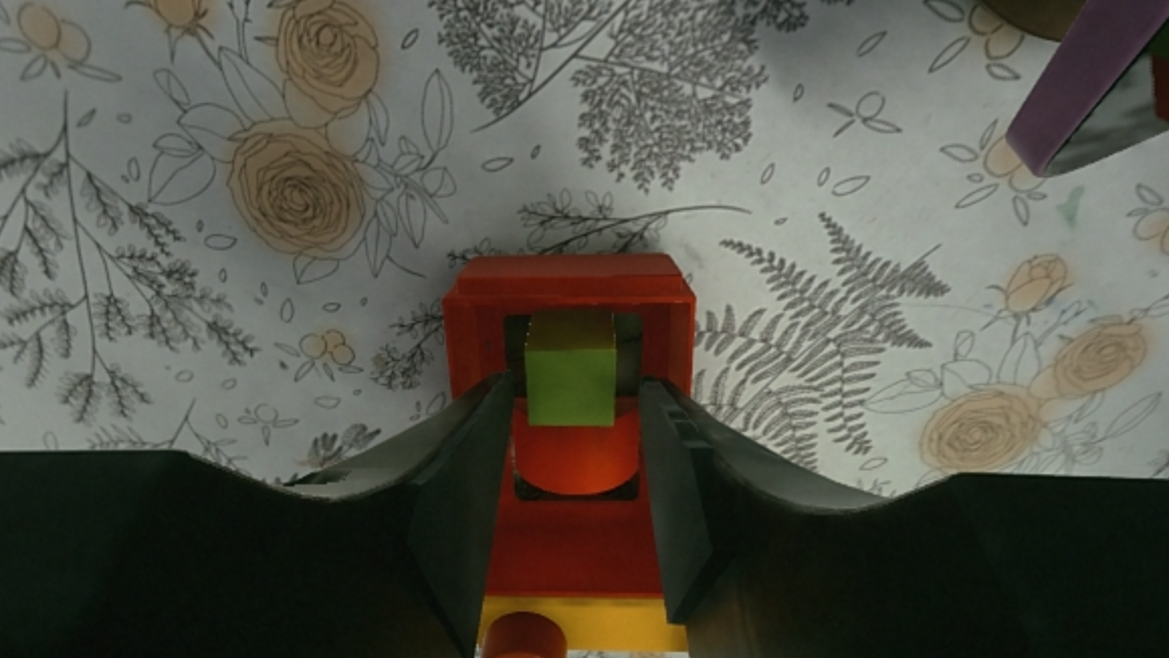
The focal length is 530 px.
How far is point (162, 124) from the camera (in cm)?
14.6
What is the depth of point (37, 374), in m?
0.185
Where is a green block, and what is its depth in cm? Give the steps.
Position in the image: (586, 390)
Edge pixels: (570, 309), (570, 425)
Apparent size = 425 - 309 = 116 px
Real size ≈ 3.5 cm
Distance = focal length × real size / apparent size = 530 × 3.5 / 116 = 16.0 cm
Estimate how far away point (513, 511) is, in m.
0.188
